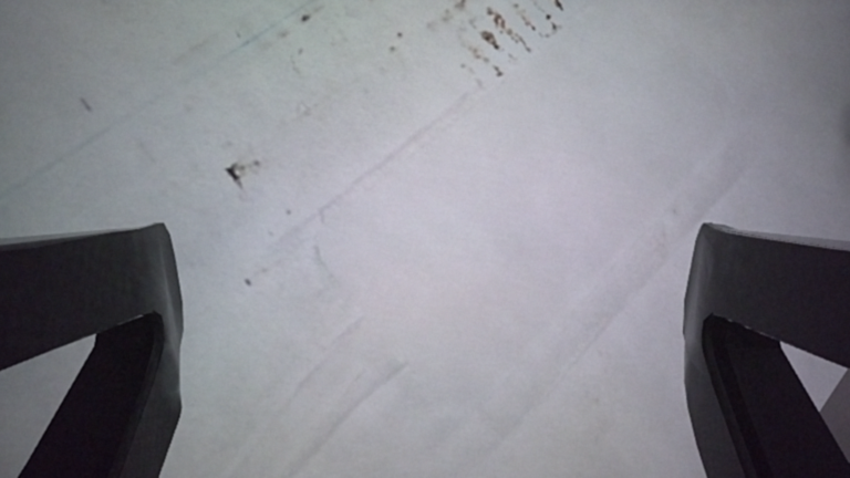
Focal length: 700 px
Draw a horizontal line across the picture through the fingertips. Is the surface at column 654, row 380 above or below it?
Below
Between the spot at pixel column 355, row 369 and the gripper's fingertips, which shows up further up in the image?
The gripper's fingertips
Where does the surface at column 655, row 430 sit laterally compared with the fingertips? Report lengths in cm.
Right 10.1 cm
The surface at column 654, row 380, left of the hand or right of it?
Right
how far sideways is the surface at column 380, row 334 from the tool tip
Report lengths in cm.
Left 1.8 cm
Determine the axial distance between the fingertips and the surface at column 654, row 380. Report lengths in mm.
183 mm
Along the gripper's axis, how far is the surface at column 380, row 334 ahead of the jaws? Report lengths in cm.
16.0 cm
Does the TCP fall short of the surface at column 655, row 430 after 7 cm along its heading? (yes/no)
Yes
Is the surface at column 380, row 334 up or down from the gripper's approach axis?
Down
